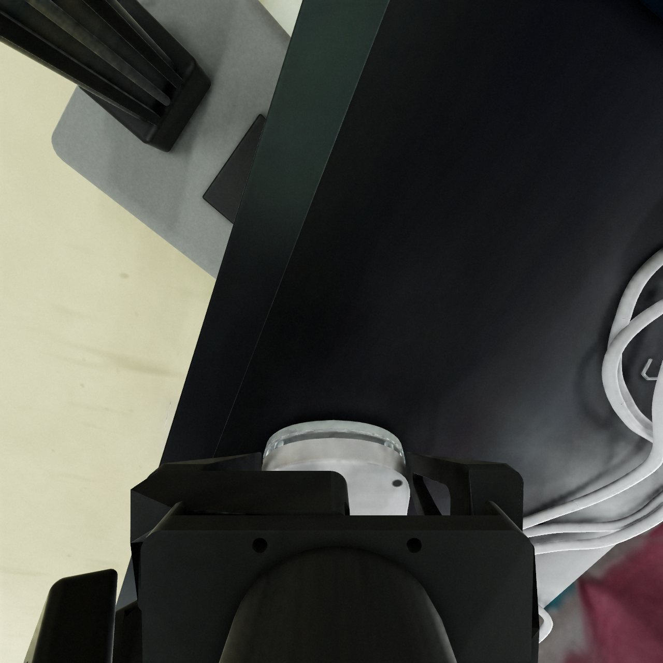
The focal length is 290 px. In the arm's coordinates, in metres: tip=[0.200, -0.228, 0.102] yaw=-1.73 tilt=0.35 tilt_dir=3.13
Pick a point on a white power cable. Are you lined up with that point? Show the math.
White power cable: at (628, 529)
Going straight down, the gripper lands at: (332, 439)
Error right in the image ≈ 0.241 m
Error up in the image ≈ -0.094 m
Image right, in the arm's axes = (cos(yaw), sin(yaw)) = (cos(-1.73), sin(-1.73)) = (-0.159, -0.987)
Image up, in the arm's axes = (-sin(yaw), cos(yaw)) = (0.987, -0.159)
Move = error right * image right + error up * image up = 0.241 * (-0.159, -0.987) + (-0.094) * (0.987, -0.159) = (-0.131, -0.223) m
Goal = tip + move = (0.200, -0.228) + (-0.131, -0.223) = (0.069, -0.451) m
Length of the move = sqrt((-0.131)^2 + (-0.223)^2) = 0.259 m
Lined up (within 0.02 m)? 0.259 >= 0.02, so no
